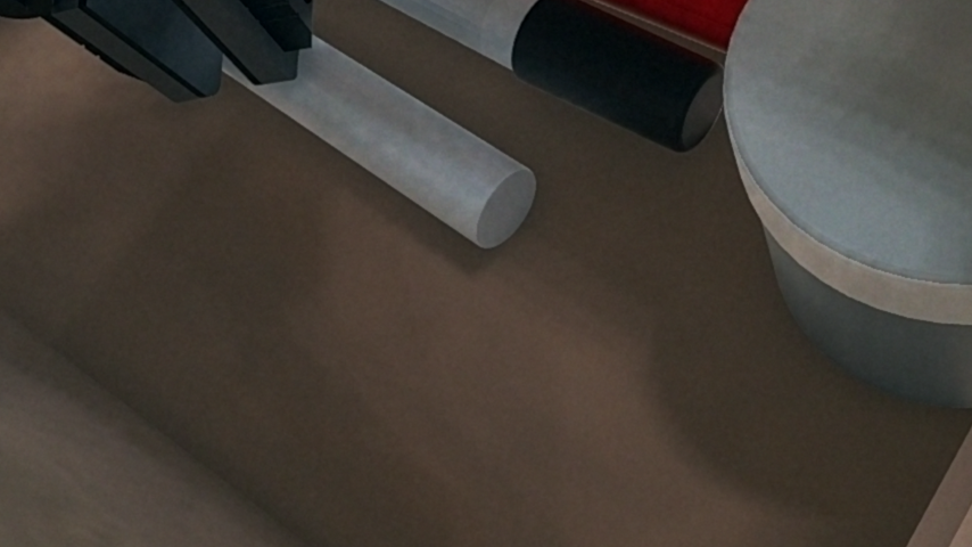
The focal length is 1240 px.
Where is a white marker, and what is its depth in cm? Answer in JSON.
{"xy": [356, 122], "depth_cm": 20.5}
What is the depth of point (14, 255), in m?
0.236
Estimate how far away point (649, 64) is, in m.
0.189
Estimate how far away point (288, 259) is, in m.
0.215
